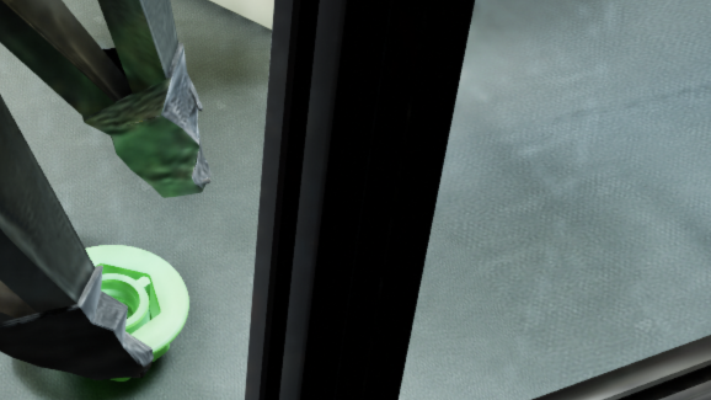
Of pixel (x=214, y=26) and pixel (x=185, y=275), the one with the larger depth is pixel (x=214, y=26).
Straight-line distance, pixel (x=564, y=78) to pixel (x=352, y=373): 194 mm.
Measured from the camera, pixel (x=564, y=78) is 425 mm away.
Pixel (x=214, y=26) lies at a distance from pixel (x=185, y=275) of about 95 mm.
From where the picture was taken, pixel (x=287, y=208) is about 230 mm away.
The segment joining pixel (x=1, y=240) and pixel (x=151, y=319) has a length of 80 mm.
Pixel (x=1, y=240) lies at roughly 254 mm from the camera.
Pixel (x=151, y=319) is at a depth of 330 mm.
